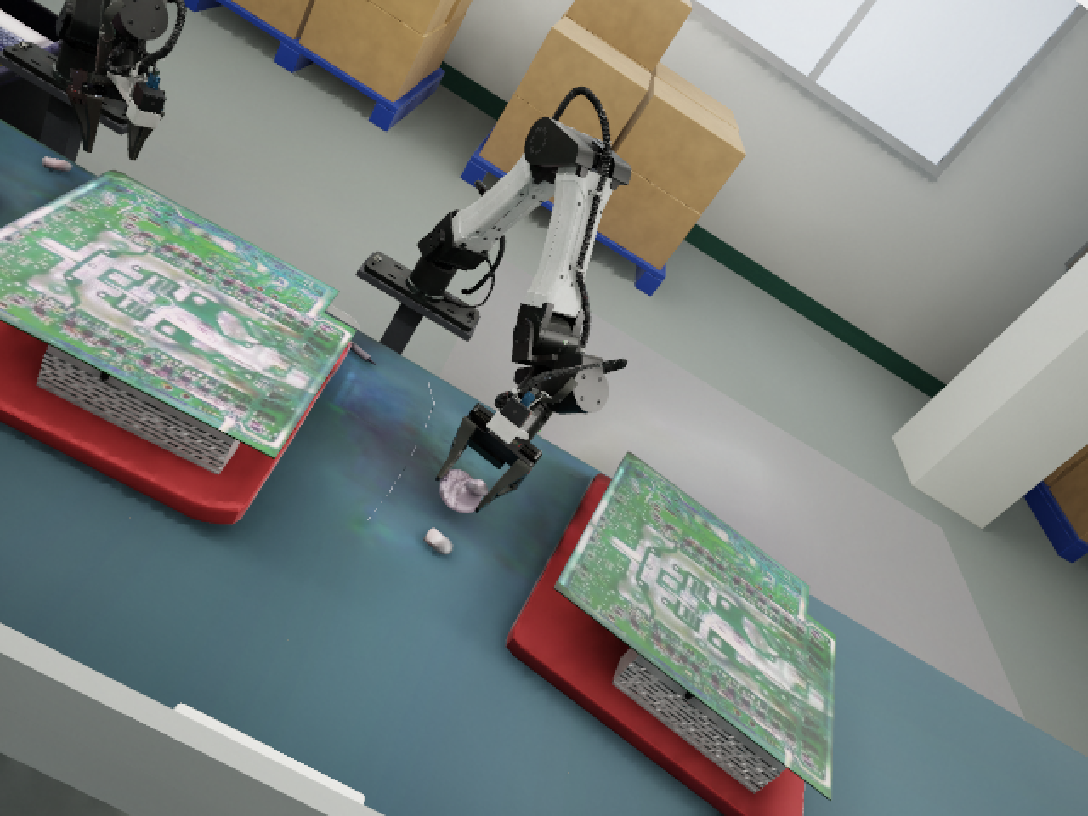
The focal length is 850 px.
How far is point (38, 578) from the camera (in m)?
0.716
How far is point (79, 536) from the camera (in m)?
0.764
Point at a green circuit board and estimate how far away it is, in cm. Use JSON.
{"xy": [213, 334], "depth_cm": 91.7}
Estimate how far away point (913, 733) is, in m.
1.212
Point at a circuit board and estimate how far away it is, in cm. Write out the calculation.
Position in the image: (692, 670)
Edges: (579, 538), (832, 727)
Apparent size = sqrt((832 - 579)^2 + (727 - 538)^2) = 316 px
Actual size ≈ 35.8 cm
Depth = focal length * actual size / apparent size = 850 * 35.8 / 316 = 96.3 cm
